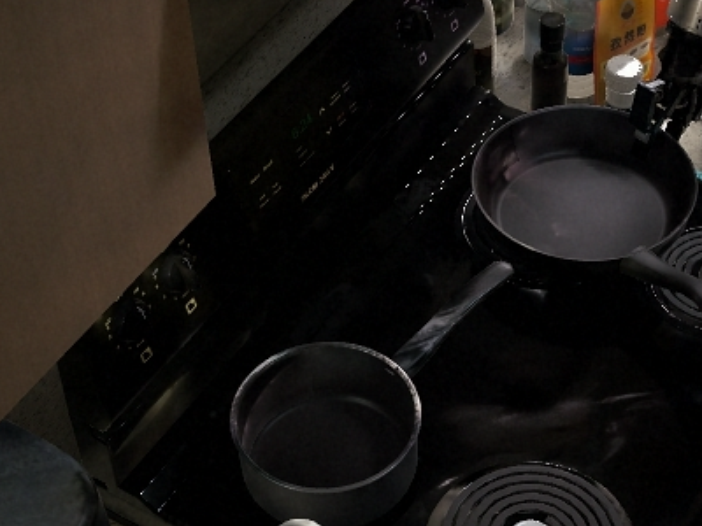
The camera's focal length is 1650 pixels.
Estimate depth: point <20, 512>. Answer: 1.49 metres
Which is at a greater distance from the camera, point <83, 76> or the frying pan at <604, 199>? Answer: The frying pan at <604, 199>
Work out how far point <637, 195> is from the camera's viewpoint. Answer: 2.05 metres
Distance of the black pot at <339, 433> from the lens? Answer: 1.81 metres
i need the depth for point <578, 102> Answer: 2.27 metres
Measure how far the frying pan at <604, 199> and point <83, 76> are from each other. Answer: 1.05 metres
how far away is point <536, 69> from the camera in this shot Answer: 2.18 metres
